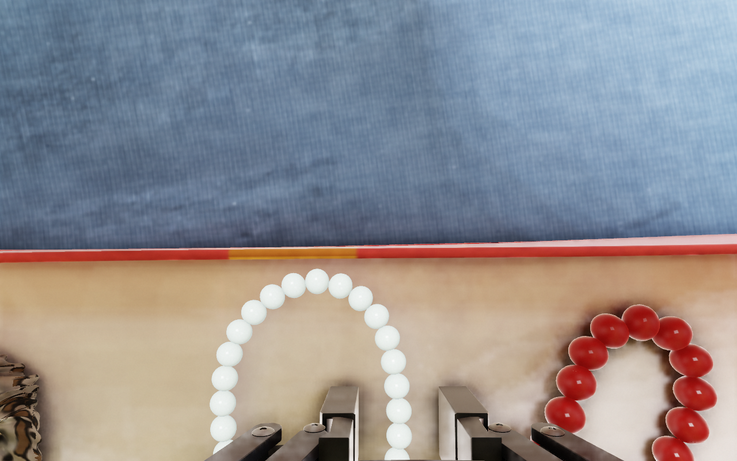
In the photo, the surface at (283,75) is found to the left of the gripper.
The gripper's remaining advance to be level with the surface at (445,170) is 0.9 cm.
In the gripper's frame, the surface at (445,170) sits relative to its pointing line, up or down, at 6.7 cm up.
